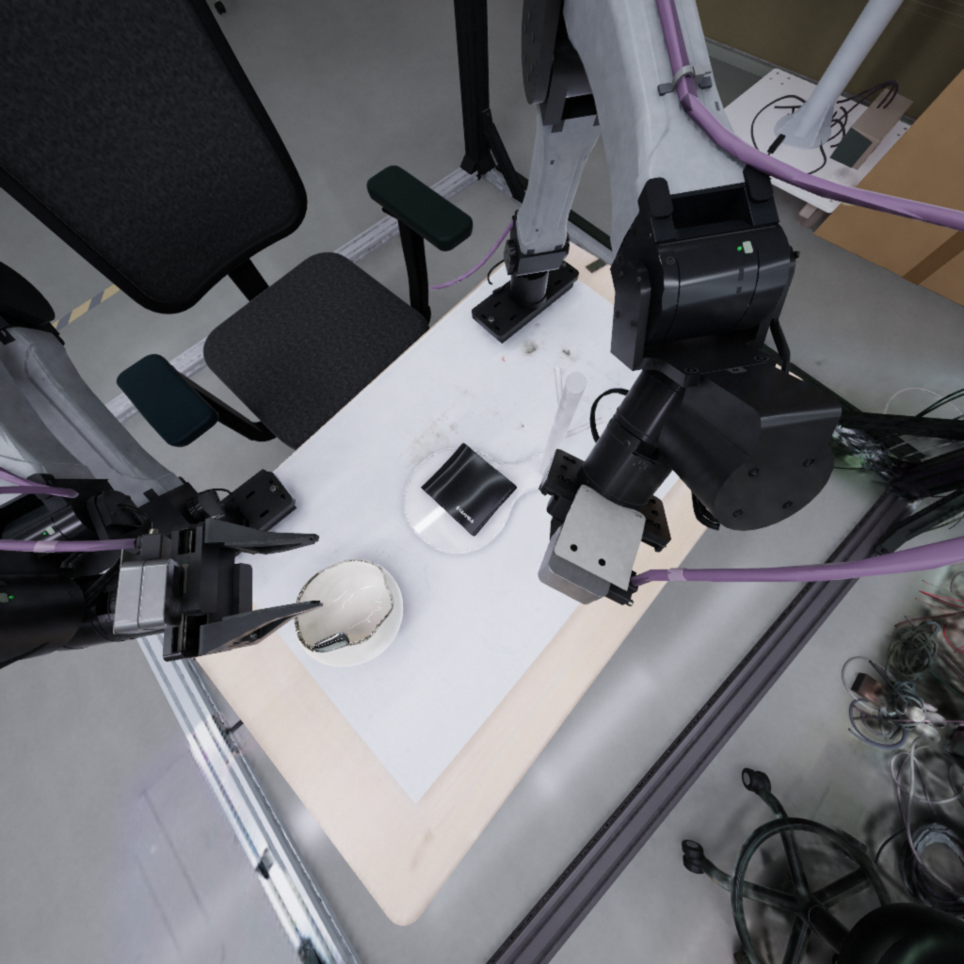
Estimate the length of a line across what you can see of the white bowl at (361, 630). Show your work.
Physical span ≈ 13.4 cm
Opposite edges: (348, 559), (348, 666)
Apparent span = 666 − 559 = 107 px
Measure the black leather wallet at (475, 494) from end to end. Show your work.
Physical span ≈ 11.0 cm
Opposite edges: (443, 465), (495, 511)
Apparent span = √((495 − 443)² + (511 − 465)²) = 69 px
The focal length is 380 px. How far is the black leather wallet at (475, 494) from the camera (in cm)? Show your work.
Depth = focal length × physical span ÷ apparent span = 380 × 11.0 ÷ 69 = 60.6 cm
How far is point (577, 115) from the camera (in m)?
0.331
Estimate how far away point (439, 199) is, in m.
0.725
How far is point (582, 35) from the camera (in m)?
0.240
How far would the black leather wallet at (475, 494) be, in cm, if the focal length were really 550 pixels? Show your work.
Depth = focal length × physical span ÷ apparent span = 550 × 11.0 ÷ 69 = 87.7 cm
